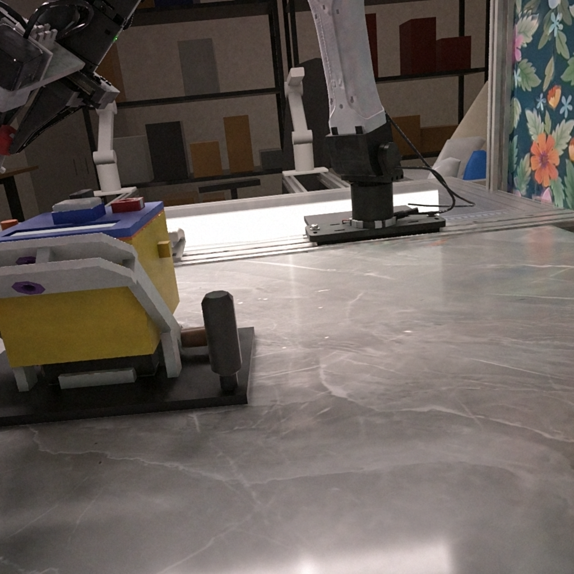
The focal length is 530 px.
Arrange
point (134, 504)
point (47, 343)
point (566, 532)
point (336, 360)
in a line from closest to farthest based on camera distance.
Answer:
1. point (566, 532)
2. point (134, 504)
3. point (47, 343)
4. point (336, 360)

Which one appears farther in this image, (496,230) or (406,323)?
(496,230)

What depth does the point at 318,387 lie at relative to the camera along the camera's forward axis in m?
0.381

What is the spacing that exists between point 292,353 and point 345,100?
391 mm

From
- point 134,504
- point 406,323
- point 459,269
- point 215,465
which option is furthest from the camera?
point 459,269

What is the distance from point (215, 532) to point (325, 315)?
0.281 m

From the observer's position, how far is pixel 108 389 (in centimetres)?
39.0

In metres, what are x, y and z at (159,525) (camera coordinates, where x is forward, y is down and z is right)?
(0.265, 0.120, -0.064)

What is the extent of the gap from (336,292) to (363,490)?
12.32 inches

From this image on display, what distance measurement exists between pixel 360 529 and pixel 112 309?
0.706 feet

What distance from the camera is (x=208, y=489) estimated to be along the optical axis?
0.287 meters

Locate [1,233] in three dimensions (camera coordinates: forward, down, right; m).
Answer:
(0.370, -0.038, -0.200)

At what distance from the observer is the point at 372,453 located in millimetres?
303

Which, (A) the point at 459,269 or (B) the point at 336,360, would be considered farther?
(A) the point at 459,269

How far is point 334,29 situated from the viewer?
643 mm

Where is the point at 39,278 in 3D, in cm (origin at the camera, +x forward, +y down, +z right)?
(29.9, -0.5, -14.0)

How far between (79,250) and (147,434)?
126 millimetres

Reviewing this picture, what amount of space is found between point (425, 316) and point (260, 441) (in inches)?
8.94

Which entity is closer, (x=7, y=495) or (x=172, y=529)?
(x=172, y=529)

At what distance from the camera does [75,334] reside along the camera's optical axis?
14.44 inches

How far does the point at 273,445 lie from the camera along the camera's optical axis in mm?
319

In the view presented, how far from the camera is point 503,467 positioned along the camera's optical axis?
0.281 m

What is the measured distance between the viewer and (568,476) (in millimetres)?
270
